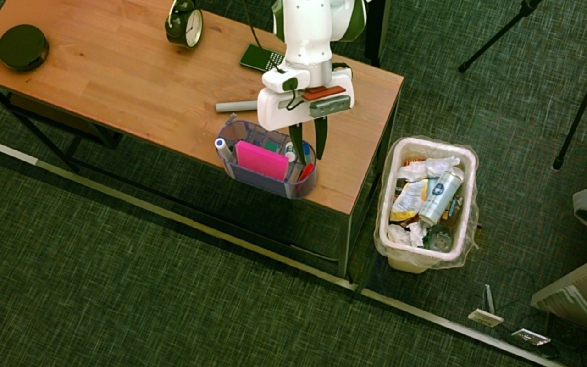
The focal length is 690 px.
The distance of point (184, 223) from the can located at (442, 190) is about 2.9 ft.
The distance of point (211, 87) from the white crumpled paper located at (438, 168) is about 2.3 ft.
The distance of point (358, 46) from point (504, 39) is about 1.7 ft.
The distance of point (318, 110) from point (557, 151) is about 4.4 ft.
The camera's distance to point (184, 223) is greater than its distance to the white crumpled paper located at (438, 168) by 1.1 ft.
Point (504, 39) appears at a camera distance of 8.0 ft.
